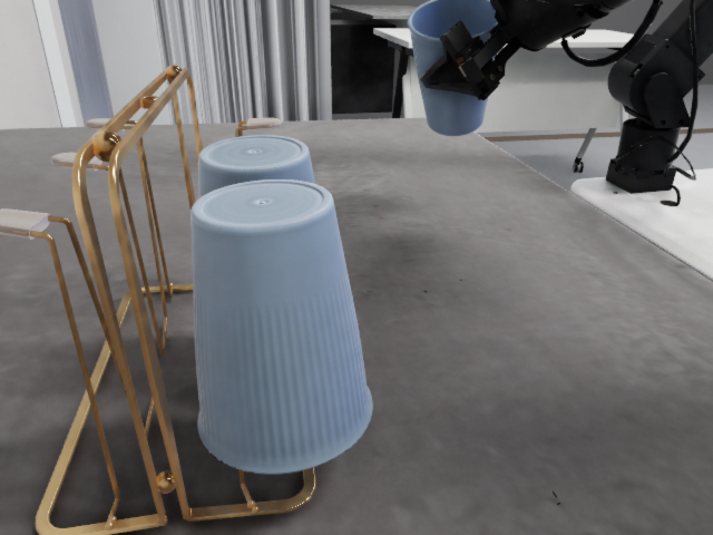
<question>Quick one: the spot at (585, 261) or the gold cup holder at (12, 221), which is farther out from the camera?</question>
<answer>spot at (585, 261)</answer>
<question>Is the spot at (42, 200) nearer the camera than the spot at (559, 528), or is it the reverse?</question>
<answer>spot at (559, 528)</answer>
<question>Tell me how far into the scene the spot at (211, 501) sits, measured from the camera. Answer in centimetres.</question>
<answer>28.2</answer>
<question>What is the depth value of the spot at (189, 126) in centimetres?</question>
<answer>95.9</answer>
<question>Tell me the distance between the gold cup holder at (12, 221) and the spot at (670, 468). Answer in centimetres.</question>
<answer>33.7</answer>
